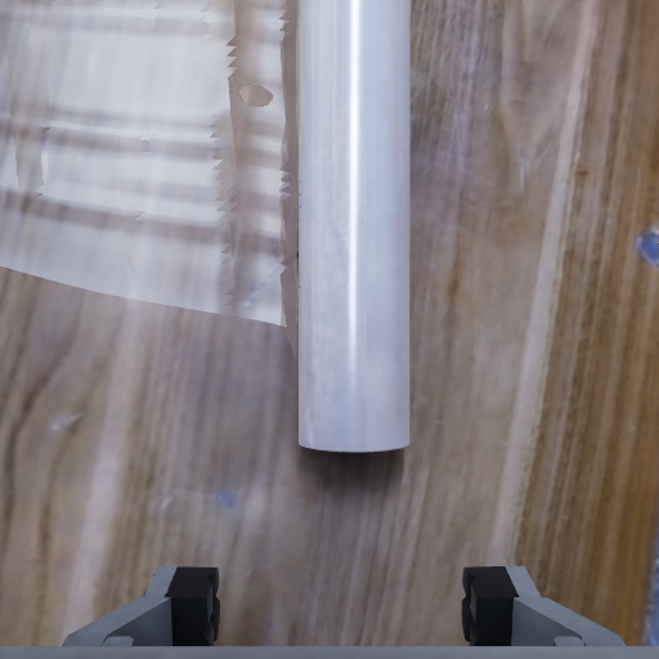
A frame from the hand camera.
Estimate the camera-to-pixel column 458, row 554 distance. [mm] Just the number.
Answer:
336
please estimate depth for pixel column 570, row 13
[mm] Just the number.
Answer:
343
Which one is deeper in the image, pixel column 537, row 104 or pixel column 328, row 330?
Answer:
pixel column 537, row 104
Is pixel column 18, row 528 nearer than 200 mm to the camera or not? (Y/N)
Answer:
N
